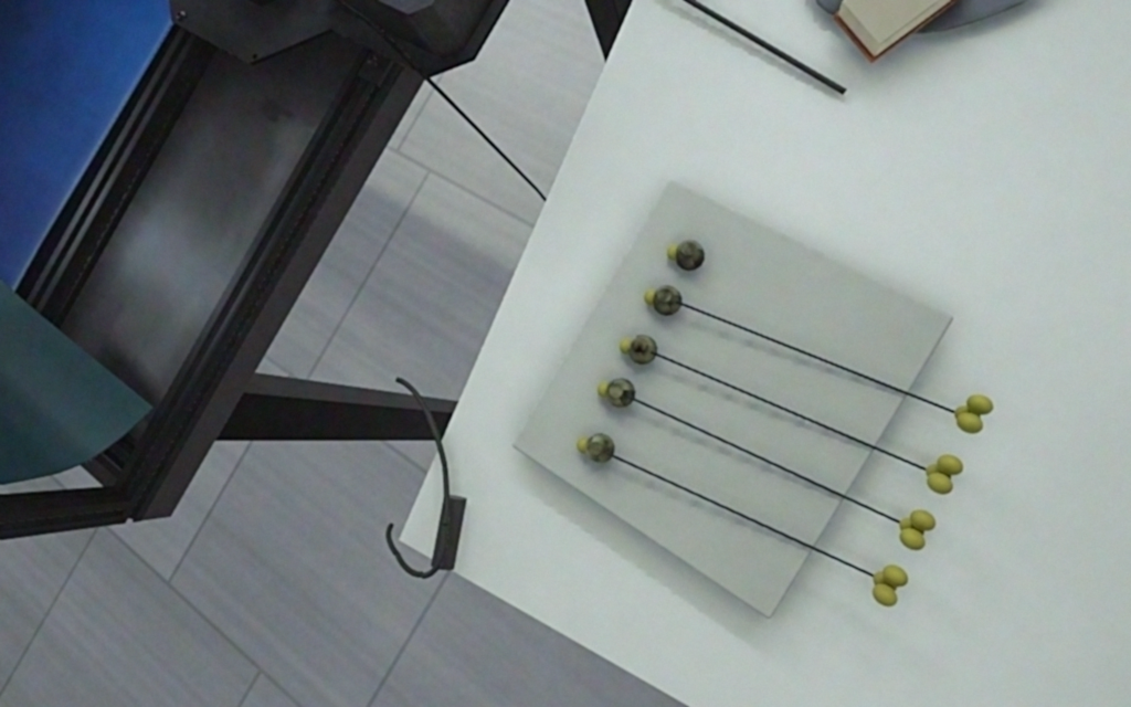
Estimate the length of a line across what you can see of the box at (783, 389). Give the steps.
Actual size ~ 19.0 cm
Edges: (681, 561), (855, 269)
Apparent size = sqrt((855 - 681)**2 + (561 - 269)**2) = 340 px
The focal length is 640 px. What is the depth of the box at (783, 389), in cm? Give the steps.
Depth = focal length * actual size / apparent size = 640 * 19.0 / 340 = 35.8 cm
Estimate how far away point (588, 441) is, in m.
0.373
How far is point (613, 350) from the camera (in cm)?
38.8
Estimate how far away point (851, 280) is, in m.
0.358
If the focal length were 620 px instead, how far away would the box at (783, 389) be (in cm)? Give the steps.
Depth = focal length * actual size / apparent size = 620 * 19.0 / 340 = 34.6 cm
